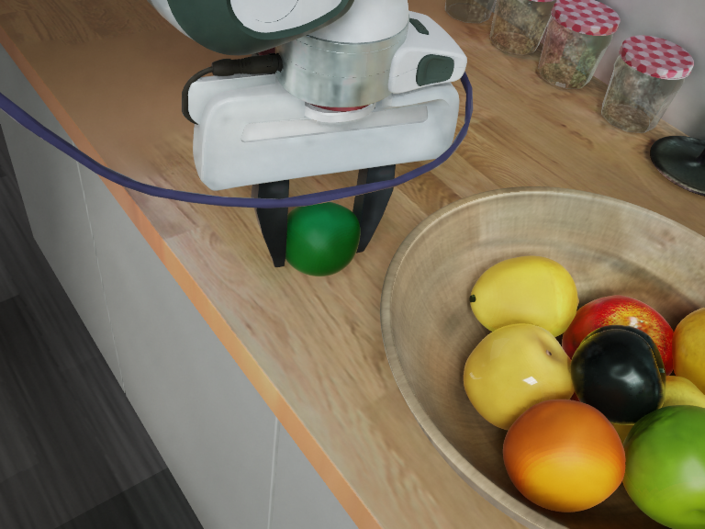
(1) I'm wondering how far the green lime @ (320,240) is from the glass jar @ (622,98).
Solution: The straight-line distance between the glass jar @ (622,98) and the green lime @ (320,240) is 488 mm.
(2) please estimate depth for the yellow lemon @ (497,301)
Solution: In camera coordinates, the yellow lemon @ (497,301) has a depth of 526 mm.
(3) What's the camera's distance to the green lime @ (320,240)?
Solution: Measured from the camera, the green lime @ (320,240) is 567 mm away.
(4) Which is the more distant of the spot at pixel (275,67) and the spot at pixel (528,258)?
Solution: In this photo, of the spot at pixel (275,67) and the spot at pixel (528,258), the more distant one is the spot at pixel (528,258).
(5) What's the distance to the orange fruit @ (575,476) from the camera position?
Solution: Measured from the camera, the orange fruit @ (575,476) is 417 mm away.
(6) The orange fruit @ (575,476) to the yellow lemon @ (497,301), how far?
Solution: As the crow flies, the orange fruit @ (575,476) to the yellow lemon @ (497,301) is 150 mm.
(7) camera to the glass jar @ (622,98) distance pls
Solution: In camera coordinates, the glass jar @ (622,98) has a depth of 844 mm.
